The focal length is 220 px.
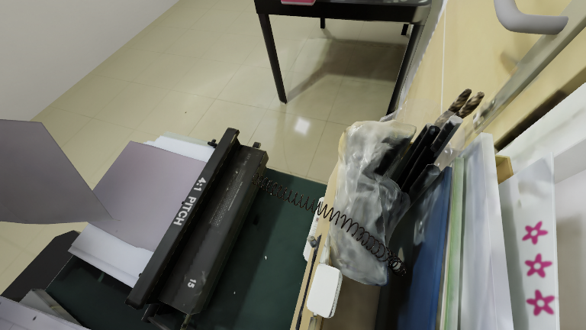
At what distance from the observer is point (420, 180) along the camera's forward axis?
0.822ft

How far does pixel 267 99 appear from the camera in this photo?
6.000 feet

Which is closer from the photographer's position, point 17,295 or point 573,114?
point 573,114

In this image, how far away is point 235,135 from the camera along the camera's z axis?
509 millimetres

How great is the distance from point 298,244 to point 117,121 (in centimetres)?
212.5

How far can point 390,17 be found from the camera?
3.320 ft

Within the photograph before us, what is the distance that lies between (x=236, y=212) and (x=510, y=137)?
0.471 meters

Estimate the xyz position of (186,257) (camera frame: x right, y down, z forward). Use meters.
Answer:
(-0.208, 0.180, 0.423)

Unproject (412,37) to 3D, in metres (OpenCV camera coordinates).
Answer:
(0.580, -0.621, 1.051)

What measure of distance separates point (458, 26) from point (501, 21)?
469 mm

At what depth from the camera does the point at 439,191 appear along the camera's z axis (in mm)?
235

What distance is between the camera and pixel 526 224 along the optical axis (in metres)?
0.185

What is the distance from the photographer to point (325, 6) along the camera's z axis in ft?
3.501

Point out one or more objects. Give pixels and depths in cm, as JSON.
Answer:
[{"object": "folder", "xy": [490, 298], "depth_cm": 15.5}, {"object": "white paper", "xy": [94, 260], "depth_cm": 45.5}, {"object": "black binding machine", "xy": [198, 262], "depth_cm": 41.5}]

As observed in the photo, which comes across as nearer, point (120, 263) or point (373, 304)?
point (373, 304)

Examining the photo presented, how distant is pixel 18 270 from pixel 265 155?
1.830m

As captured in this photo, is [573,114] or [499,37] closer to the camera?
[573,114]

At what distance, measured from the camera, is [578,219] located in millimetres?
225
